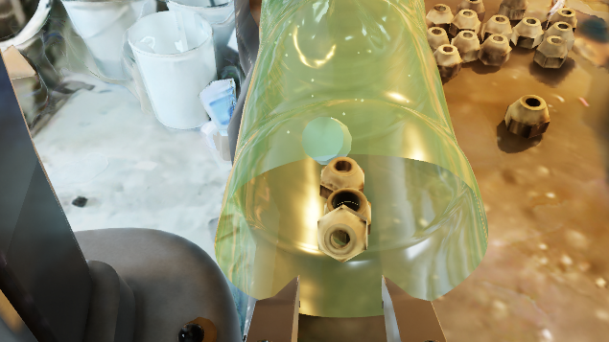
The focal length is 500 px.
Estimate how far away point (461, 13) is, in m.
0.381
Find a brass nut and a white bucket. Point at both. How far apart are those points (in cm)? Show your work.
Brass nut: at (519, 118), depth ≈ 31.0 cm
White bucket: at (163, 70), depth ≈ 133.3 cm
Offset across the image ≈ 65.9 cm
Depth offset = 133.3 - 31.0 = 102.3 cm
Straight-line distance = √(offset across the image² + depth offset²) = √(65.9² + 102.3²) = 121.7 cm
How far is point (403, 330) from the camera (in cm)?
13.9
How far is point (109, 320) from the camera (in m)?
0.715
